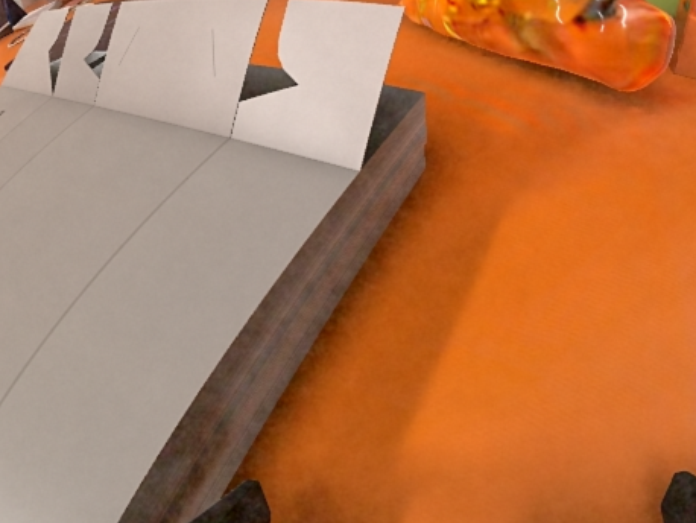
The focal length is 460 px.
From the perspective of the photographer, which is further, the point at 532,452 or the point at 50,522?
the point at 532,452

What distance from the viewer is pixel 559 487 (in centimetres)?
10.8

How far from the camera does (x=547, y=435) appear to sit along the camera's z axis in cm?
11.8

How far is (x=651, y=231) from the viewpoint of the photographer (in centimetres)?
15.7

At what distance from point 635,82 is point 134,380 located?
0.243 meters

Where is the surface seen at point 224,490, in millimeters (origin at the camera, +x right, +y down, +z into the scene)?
(-39, 67, 122)

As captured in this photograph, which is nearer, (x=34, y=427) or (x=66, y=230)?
(x=34, y=427)

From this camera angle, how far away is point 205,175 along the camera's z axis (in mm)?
151

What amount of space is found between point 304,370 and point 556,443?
0.081 meters

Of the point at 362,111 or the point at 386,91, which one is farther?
the point at 386,91

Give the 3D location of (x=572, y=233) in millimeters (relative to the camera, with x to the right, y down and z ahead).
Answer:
(87, -10, 164)

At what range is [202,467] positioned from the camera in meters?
0.109

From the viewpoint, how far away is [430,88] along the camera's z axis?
24.3cm

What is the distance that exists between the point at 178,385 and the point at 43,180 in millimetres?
130

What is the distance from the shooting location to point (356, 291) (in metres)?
0.162

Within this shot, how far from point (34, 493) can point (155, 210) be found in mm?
93

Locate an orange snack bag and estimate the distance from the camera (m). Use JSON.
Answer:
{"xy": [604, 9], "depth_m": 0.177}

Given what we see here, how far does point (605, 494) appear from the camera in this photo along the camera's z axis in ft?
0.337
